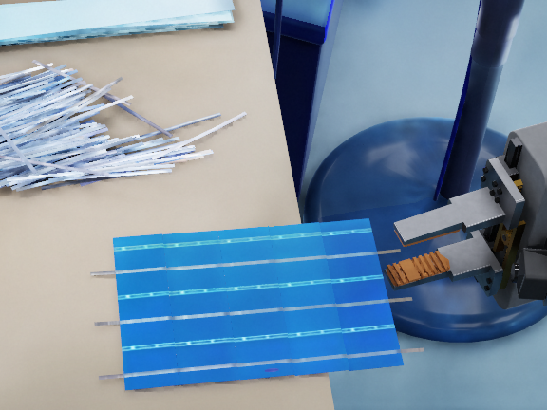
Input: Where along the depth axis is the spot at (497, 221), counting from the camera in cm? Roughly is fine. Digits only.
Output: 81
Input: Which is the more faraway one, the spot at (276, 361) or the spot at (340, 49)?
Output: spot at (340, 49)
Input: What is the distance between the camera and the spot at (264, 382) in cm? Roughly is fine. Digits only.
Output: 76
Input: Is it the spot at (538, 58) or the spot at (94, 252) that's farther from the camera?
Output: spot at (538, 58)
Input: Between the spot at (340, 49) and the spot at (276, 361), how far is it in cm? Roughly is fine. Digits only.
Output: 129
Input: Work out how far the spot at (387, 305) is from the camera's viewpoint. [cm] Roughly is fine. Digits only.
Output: 80
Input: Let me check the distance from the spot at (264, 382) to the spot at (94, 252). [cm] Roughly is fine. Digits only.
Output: 14
